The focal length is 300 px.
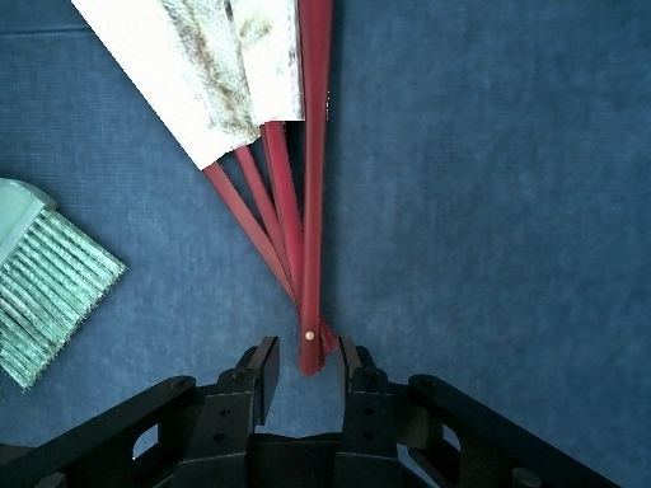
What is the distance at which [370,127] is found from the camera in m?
0.17

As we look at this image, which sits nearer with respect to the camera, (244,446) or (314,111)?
(244,446)

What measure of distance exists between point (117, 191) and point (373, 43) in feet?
0.59

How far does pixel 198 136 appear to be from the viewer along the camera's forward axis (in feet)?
0.59

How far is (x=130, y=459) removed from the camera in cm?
7.8

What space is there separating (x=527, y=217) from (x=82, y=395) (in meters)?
0.32

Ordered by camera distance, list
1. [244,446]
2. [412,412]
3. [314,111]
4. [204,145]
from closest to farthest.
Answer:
[244,446] < [412,412] < [314,111] < [204,145]

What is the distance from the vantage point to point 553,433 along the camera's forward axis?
180mm

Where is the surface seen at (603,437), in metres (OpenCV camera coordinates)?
(0.162, 0.113, 0.177)

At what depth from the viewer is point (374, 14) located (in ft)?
0.55

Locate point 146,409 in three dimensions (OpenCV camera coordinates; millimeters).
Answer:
(-50, 46, 85)

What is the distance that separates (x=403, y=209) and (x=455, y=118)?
57 mm

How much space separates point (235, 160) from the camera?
0.18 m

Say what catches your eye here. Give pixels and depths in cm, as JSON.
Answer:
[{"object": "light green dustpan brush", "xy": [34, 329], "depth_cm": 20.6}, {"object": "paper fan", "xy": [168, 47], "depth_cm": 17.2}]

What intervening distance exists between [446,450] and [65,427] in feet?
0.88

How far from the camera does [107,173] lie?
19.6cm

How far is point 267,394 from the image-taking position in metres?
0.12

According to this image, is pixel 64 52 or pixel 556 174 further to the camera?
pixel 64 52
